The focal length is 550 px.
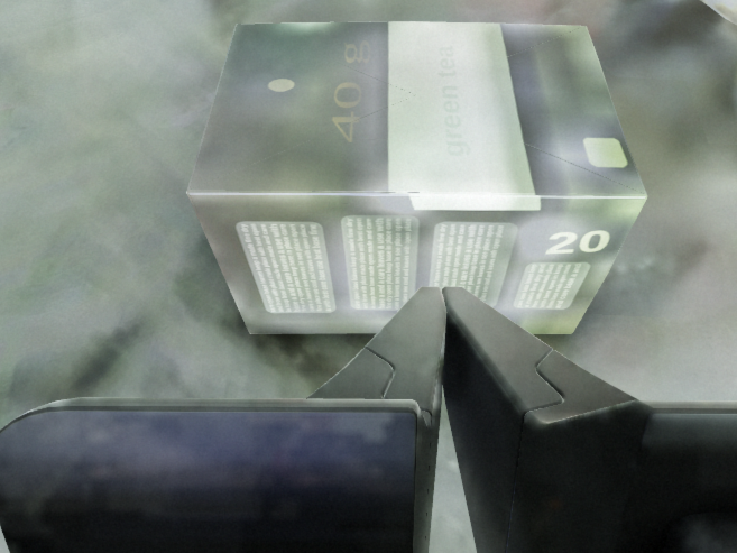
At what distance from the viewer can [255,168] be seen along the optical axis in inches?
6.31

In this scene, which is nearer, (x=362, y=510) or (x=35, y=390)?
(x=362, y=510)

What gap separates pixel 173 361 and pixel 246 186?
0.320ft

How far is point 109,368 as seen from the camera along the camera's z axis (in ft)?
0.732

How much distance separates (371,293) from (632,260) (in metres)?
0.126

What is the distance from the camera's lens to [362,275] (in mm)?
188

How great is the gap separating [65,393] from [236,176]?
0.119 meters

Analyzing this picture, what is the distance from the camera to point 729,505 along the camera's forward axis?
3.8 cm

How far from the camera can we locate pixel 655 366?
21.3 cm

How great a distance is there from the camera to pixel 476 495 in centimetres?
8.1

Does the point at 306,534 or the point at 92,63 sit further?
the point at 92,63

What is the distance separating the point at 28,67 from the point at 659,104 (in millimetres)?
366

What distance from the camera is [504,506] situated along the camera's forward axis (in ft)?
0.223

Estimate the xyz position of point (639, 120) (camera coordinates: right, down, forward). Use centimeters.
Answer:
(15.2, -8.7, 29.5)

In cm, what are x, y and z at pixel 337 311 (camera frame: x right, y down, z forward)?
(-1.1, 1.3, 21.0)

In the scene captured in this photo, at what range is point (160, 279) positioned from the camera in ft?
0.806

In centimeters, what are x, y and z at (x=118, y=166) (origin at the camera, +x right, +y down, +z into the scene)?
(-12.4, -5.6, 28.6)

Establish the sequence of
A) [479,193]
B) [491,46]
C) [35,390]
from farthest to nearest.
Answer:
[35,390]
[491,46]
[479,193]

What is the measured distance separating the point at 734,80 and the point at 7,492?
391 mm

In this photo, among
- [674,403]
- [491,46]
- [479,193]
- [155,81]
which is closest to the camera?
[674,403]

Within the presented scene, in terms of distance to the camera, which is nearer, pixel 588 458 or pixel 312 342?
pixel 588 458

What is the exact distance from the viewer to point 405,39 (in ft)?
0.629

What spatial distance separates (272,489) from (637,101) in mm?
332
